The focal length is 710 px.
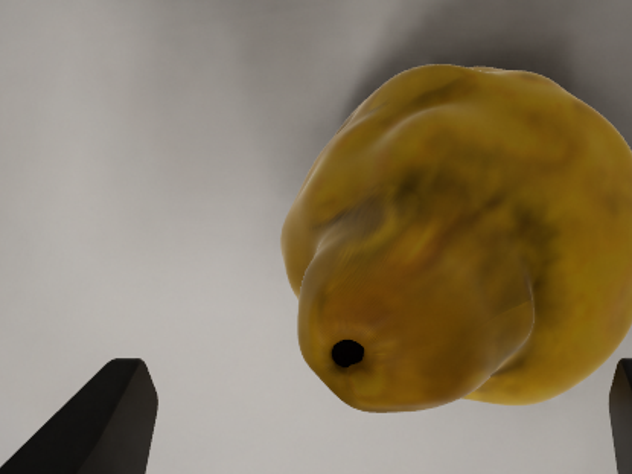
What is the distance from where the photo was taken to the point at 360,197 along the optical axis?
0.381 ft

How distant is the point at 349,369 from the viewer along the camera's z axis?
0.09 m

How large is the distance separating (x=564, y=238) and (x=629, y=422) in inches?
1.37

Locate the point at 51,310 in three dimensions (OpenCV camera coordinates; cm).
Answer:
(-6.8, 1.9, 20.2)

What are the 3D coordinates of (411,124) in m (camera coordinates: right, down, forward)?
(0.016, -0.019, 0.114)

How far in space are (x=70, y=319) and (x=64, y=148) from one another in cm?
4.8

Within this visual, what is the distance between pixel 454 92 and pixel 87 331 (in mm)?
126

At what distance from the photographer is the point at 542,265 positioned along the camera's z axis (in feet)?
0.37

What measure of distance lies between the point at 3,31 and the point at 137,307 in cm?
7.4

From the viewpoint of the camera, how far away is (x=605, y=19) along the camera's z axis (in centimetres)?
15.0

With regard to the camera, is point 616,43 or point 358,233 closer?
point 358,233

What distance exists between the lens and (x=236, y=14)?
163 mm

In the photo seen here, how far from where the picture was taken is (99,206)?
0.615ft

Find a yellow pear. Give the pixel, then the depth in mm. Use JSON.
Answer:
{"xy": [401, 226], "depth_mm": 102}

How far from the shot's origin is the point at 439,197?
10.8 cm

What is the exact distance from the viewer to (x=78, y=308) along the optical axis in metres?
0.20
